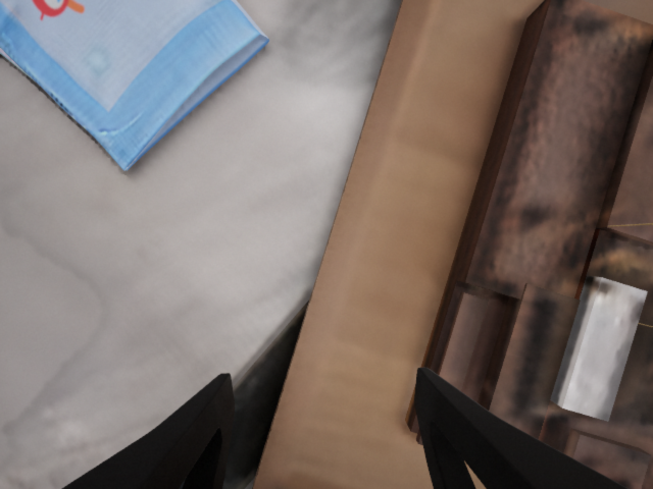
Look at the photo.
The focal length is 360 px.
What is the distance between the camera and the spot at pixel (387, 116)? Answer in a sentence. Answer: In this image, the depth of the spot at pixel (387, 116) is roughly 24.4cm.
What is the distance between the camera and the spot at pixel (407, 115)? Answer in a sentence. Answer: In this image, the depth of the spot at pixel (407, 115) is roughly 24.5cm.
What is the distance between the camera and the spot at pixel (424, 331)? Answer in a sentence. Answer: In this image, the depth of the spot at pixel (424, 331) is roughly 24.6cm.
What is the distance between the camera and the spot at pixel (621, 21)? Answer in a sentence. Answer: In this image, the depth of the spot at pixel (621, 21) is roughly 22.2cm.
What is the distance between the camera and the spot at pixel (516, 457)? Answer in a sentence. Answer: In this image, the depth of the spot at pixel (516, 457) is roughly 6.1cm.
What is the distance between the camera and the spot at pixel (502, 209)? Answer in a sentence. Answer: In this image, the depth of the spot at pixel (502, 209) is roughly 22.0cm.
